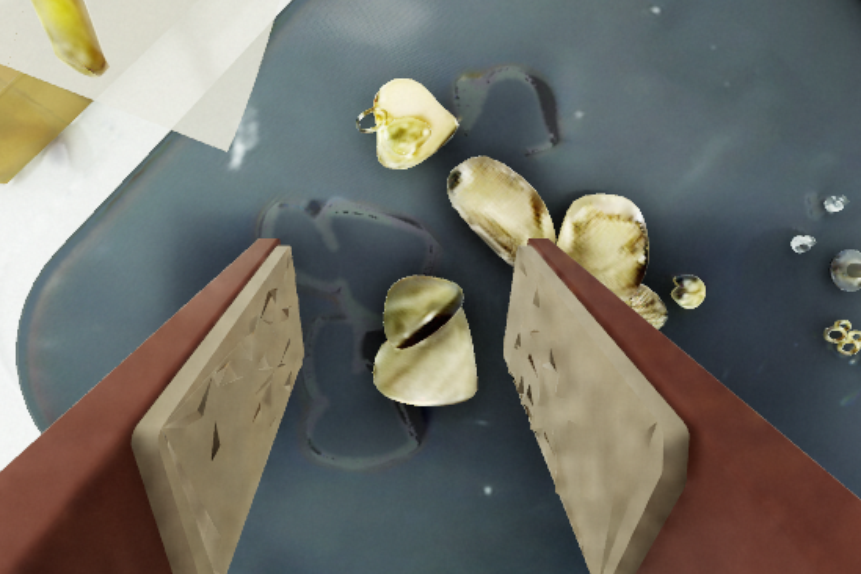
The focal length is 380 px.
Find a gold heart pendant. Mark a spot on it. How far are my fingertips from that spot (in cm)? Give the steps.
Where the fingertips would meet: at (404, 303), depth ≈ 6.8 cm
Gold heart pendant: at (414, 126), depth ≈ 8.8 cm
Ahead = object depth - fingertip depth = 8.8 - 6.8 = 2.0 cm
Right of the fingertips ≈ 0.2 cm
Down from the fingertips ≈ -3.9 cm
Distance = √(ahead² + right² + down²) = √(2.0² + 0.2² + (-3.9)²) = 4.4 cm
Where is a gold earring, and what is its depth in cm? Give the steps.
Pixel: (438, 366)
Opposite edges: (386, 341), (471, 341)
Apparent span = 471 - 386 = 85 px
Physical span ≈ 2.0 cm
Distance from the camera = focal length · physical span / apparent span = 380 · 2.0 / 85 = 8.9 cm
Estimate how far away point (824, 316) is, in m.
0.09
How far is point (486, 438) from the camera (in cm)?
9.3
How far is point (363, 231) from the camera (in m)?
0.09
